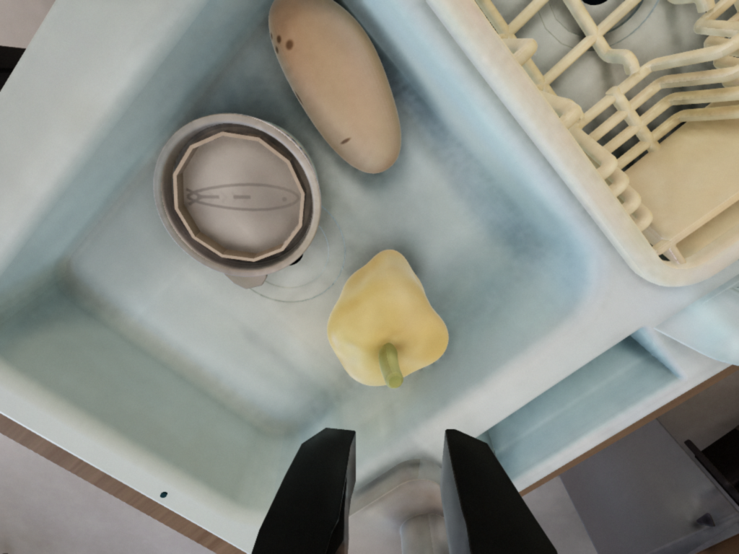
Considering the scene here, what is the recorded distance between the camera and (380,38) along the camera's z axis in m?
0.155

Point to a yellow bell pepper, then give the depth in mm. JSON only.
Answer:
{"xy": [369, 311], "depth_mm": 157}

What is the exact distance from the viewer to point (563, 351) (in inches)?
6.64

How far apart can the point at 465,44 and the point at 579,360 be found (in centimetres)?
12.9

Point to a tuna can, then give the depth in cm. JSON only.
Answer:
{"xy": [177, 193], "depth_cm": 16.4}

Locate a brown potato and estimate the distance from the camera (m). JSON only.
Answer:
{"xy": [328, 39], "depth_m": 0.141}

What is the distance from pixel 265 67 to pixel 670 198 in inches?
6.61

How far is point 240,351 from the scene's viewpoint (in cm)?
23.3

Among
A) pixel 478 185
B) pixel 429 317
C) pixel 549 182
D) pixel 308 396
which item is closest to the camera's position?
pixel 549 182

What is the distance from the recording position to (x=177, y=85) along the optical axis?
15.2 centimetres

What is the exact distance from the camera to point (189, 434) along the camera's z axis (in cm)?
21.6

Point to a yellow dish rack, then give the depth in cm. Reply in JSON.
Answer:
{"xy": [676, 190], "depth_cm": 15.3}

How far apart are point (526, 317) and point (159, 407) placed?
0.188 meters

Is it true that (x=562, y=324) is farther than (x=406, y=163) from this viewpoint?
No

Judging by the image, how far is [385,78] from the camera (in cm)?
15.4

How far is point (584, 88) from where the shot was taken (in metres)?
0.175

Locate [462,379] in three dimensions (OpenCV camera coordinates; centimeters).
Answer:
(4.3, 4.7, 18.8)

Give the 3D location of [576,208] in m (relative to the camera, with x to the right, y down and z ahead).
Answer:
(0.072, -0.024, 0.143)

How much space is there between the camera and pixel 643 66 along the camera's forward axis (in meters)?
0.156

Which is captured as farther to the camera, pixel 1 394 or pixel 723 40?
pixel 1 394

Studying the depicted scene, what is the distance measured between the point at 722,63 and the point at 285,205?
0.174 metres
